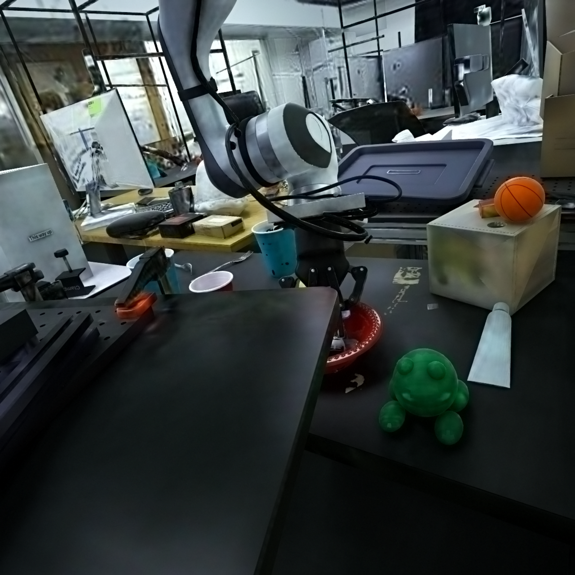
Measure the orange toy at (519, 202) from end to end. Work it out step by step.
Real size: about 6.2 cm
Endpoints: (519, 176), (519, 221)
Size in pixels = 221 - 176 = 45 px
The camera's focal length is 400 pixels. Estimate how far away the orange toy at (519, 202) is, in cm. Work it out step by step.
Depth = focal length * real size / size in pixels = 400 * 6.2 / 45 = 55.1 cm
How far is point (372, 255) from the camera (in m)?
1.34
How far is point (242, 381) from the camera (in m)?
0.29
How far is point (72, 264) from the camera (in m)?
1.38
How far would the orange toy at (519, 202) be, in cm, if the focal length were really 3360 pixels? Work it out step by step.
Depth = focal length * real size / size in pixels = 3360 * 6.2 / 45 = 462.9 cm
